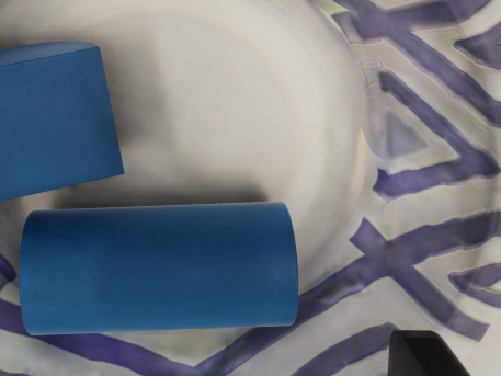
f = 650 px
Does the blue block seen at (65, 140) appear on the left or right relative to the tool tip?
Left.
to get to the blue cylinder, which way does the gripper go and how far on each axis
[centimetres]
Left: 1.2 centimetres, up: 0.6 centimetres and forward: 3.0 centimetres.
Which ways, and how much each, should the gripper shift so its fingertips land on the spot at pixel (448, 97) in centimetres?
Right: 5.6 centimetres, up: 4.0 centimetres and forward: 2.4 centimetres.
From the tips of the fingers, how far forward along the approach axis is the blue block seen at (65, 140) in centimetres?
3.4 centimetres.
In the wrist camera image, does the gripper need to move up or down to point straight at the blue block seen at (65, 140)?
Up.
